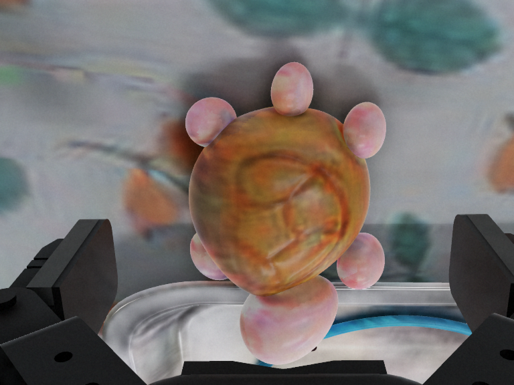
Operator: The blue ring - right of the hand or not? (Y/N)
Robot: Y
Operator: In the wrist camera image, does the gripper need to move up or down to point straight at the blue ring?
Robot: down
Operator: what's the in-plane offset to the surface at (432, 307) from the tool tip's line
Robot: right 57 mm, then down 51 mm
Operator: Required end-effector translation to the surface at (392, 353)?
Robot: right 47 mm, then down 78 mm, then forward 62 mm
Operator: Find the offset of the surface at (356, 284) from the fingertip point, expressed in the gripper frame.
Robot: right 22 mm, then down 16 mm, then forward 7 mm
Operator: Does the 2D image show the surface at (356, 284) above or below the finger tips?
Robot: below
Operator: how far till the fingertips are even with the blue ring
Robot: 50 mm
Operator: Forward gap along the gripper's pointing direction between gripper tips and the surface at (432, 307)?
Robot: 52 mm
